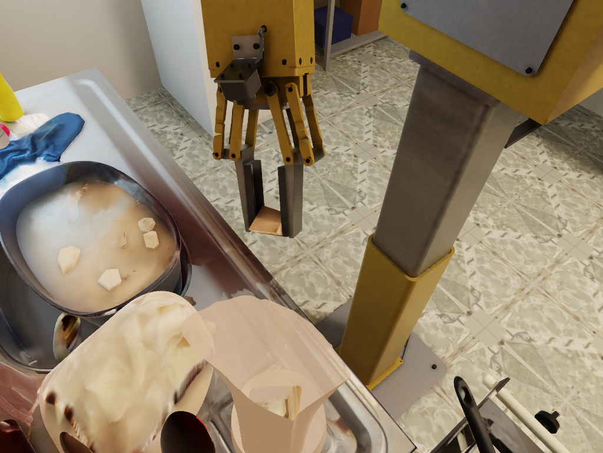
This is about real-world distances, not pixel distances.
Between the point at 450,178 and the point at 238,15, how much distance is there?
511 millimetres

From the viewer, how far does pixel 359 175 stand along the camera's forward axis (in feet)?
7.39

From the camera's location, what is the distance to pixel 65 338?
745mm

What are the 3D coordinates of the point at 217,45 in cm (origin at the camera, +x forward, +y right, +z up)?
(34.6, -6.9, 14.9)

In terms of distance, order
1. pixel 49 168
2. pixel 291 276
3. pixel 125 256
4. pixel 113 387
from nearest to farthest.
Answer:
pixel 113 387, pixel 125 256, pixel 49 168, pixel 291 276

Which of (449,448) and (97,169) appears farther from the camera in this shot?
(97,169)

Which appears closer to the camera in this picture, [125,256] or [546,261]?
[125,256]

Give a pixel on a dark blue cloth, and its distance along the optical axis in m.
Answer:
(39, 143), 0.964 m

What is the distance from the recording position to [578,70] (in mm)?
485

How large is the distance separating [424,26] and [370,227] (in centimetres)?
145.4

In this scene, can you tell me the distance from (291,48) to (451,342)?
5.232 feet

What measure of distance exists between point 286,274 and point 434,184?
45.67 inches

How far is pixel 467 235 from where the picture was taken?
2.02 metres

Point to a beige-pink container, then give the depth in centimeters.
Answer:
[282, 347], 54.9 centimeters

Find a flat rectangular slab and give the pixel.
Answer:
(267, 216)

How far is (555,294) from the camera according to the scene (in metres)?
1.83

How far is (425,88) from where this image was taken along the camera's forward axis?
0.68m

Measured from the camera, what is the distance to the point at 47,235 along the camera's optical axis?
0.82 meters

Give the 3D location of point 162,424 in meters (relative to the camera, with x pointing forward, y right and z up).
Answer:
(0.523, -0.173, -0.246)

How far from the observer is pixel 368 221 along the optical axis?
205.3 cm

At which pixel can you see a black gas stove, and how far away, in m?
(503, 436), 0.706 m
